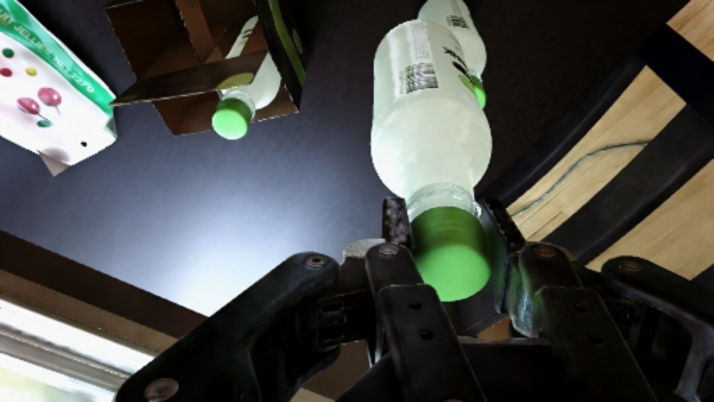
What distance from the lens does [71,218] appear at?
644 mm

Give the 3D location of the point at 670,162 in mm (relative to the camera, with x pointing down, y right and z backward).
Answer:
(-35, 282, -457)

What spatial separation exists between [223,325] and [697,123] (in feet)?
1.569

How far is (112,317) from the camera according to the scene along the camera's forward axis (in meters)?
1.242

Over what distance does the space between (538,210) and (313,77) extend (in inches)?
48.42

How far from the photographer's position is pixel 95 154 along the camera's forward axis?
1.908 ft

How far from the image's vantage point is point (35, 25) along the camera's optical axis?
47.7 centimetres

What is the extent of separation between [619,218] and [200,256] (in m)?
0.506

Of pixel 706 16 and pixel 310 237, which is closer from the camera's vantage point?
pixel 310 237

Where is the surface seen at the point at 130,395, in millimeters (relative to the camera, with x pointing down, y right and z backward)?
(31, -37, -82)

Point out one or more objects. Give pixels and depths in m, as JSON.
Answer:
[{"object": "bottle", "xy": [416, 71], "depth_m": 0.211}]

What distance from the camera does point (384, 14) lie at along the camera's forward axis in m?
0.473

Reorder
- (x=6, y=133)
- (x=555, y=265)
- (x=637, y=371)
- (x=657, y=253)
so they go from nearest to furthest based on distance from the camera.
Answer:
(x=637, y=371)
(x=555, y=265)
(x=6, y=133)
(x=657, y=253)

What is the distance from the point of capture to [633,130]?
1.384m

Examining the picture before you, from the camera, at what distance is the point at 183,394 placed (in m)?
0.082

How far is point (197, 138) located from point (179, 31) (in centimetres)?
12.2

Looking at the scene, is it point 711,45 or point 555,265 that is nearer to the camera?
point 555,265

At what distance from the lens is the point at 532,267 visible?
120 mm
